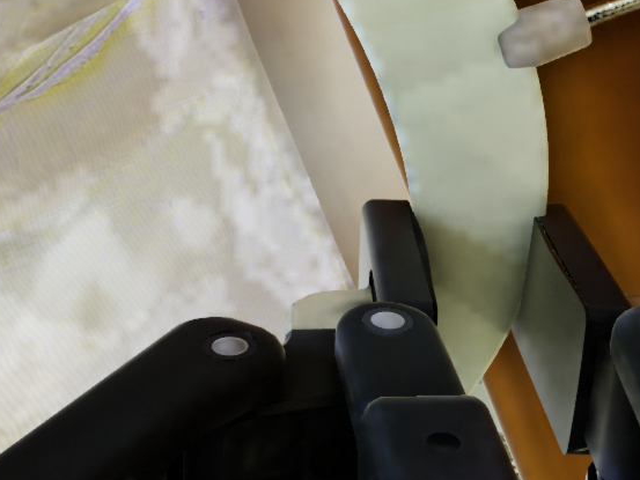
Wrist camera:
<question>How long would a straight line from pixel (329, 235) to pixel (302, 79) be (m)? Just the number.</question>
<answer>0.22</answer>
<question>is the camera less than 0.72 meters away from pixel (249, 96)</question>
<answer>no</answer>
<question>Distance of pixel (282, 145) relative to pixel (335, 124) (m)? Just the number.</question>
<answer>0.18</answer>
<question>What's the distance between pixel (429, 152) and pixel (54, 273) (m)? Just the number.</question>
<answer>0.89</answer>
